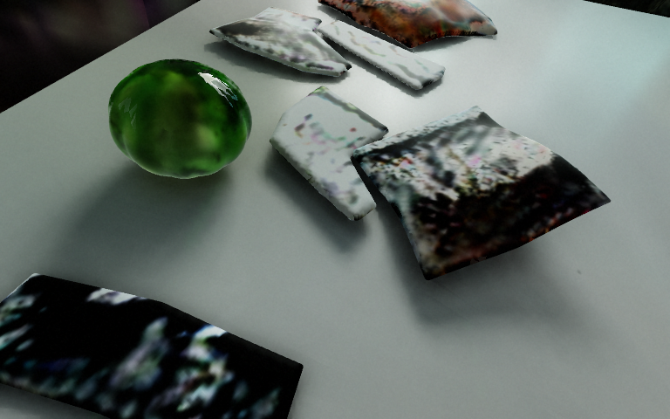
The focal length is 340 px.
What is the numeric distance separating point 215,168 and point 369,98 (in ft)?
0.482

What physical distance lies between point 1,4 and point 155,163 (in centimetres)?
138.0

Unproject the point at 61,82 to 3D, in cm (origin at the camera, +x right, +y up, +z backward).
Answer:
(-18.2, 8.5, -22.8)

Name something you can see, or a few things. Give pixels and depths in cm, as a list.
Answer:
- white sachet [383, 56]: 31.0 cm
- flat irregular packet [274, 24]: 30.6 cm
- green ball [151, 103]: 14.4 cm
- white packet [323, 113]: 22.6 cm

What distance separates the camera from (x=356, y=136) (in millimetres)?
215

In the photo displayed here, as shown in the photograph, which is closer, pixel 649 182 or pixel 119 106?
pixel 119 106

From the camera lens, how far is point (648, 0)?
1003 millimetres

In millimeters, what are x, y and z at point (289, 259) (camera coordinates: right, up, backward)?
(-21, -23, -155)

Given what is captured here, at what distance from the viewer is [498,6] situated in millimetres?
506

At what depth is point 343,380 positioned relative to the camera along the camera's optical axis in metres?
0.123

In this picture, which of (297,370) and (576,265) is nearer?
(297,370)

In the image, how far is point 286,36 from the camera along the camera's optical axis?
29.7 centimetres

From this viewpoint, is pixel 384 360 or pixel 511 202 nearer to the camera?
pixel 384 360

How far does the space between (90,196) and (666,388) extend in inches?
10.35

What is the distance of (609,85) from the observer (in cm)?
34.7

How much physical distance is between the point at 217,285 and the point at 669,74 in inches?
21.12

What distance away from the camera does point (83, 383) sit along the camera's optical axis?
108 millimetres

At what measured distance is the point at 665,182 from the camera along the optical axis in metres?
0.238
